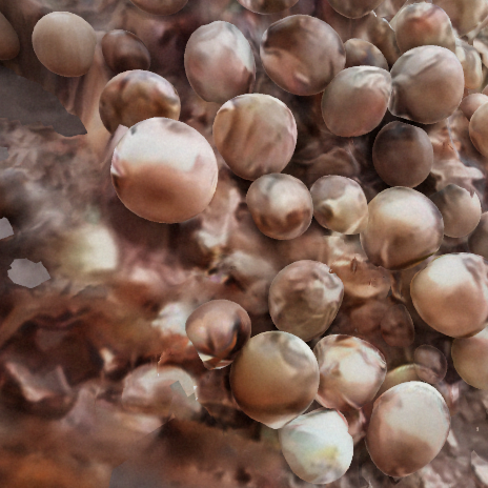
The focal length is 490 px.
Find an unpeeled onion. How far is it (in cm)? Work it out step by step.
Pixel: (219, 55)
Endpoints: (186, 73), (252, 51)
Size in pixels = √((252 − 186)² + (73 − 51)²) = 70 px
Actual size ≈ 7.0 cm
Depth = focal length × actual size / size in pixels = 490 × 7.0 / 70 = 49.0 cm
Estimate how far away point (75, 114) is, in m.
0.530
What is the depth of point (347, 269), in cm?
49.6
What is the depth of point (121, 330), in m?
0.437
